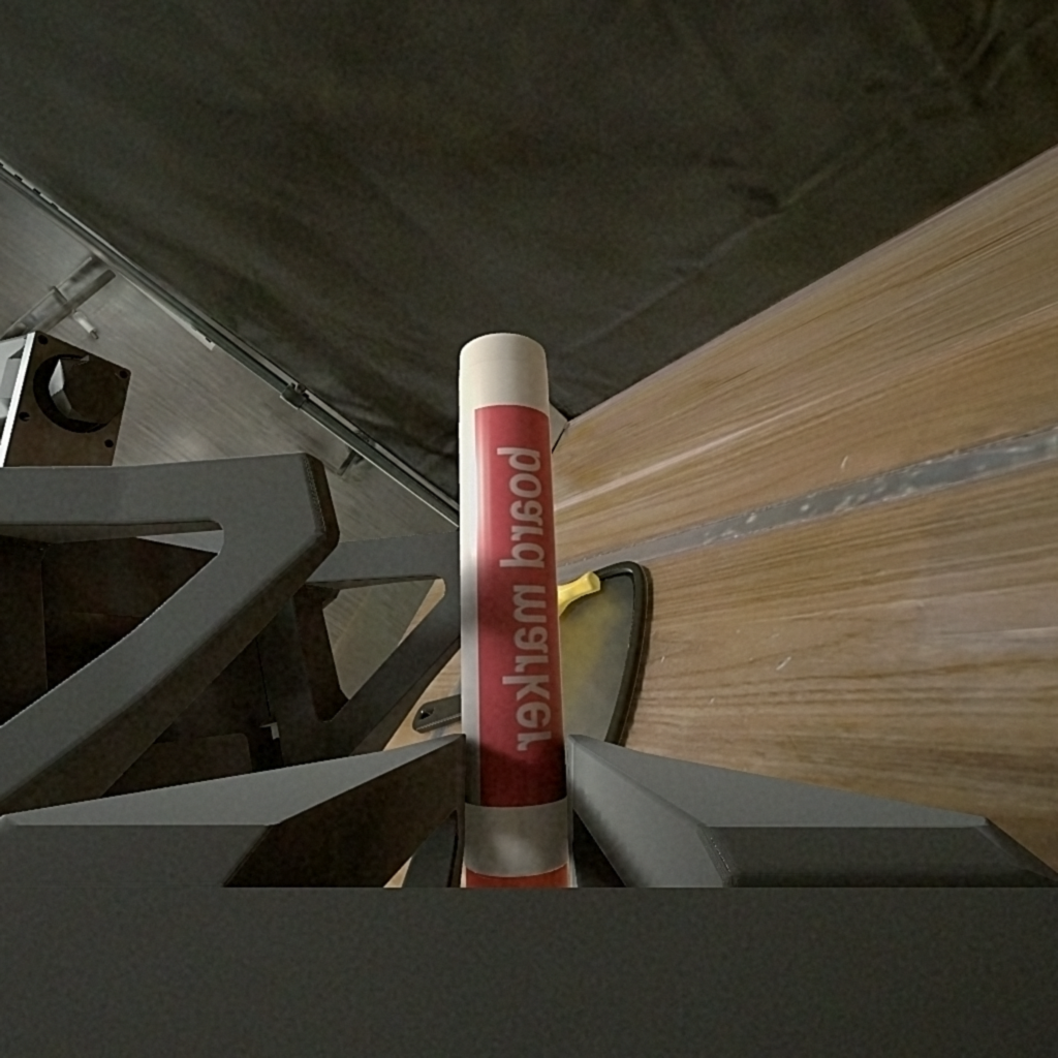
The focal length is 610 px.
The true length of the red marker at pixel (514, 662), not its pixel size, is 9cm.
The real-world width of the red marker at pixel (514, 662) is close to 2cm.
